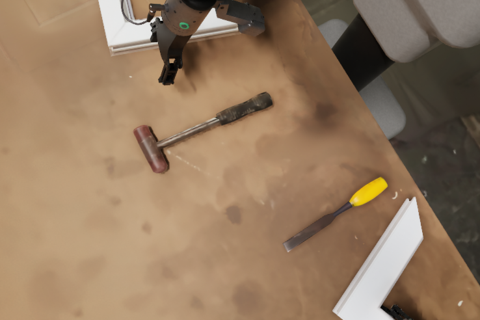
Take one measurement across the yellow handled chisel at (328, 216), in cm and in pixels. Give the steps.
True size ≈ 23.9 cm
Opposite edges: (283, 245), (385, 181)
Size in pixels = √((385 - 283)² + (245 - 181)²) = 120 px
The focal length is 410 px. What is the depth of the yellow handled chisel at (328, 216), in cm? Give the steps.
Distance from the camera = focal length × true size / size in pixels = 410 × 23.9 / 120 = 81.7 cm
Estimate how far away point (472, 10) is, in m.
0.509
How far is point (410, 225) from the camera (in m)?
0.799
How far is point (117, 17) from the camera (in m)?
0.770
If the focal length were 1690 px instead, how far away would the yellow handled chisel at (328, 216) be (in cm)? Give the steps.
Distance from the camera = focal length × true size / size in pixels = 1690 × 23.9 / 120 = 336.6 cm
